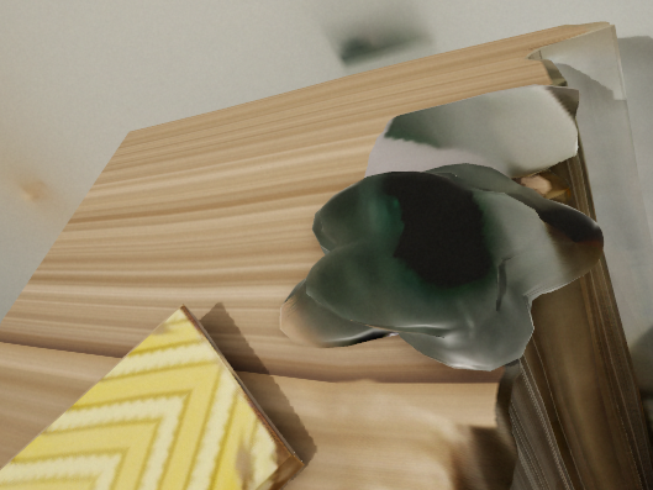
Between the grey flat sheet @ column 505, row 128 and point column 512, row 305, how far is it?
193 mm
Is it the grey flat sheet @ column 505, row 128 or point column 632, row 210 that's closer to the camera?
the grey flat sheet @ column 505, row 128
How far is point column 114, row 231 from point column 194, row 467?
411 mm
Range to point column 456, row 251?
423 mm
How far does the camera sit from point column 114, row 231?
752 mm
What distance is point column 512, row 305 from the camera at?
394 mm
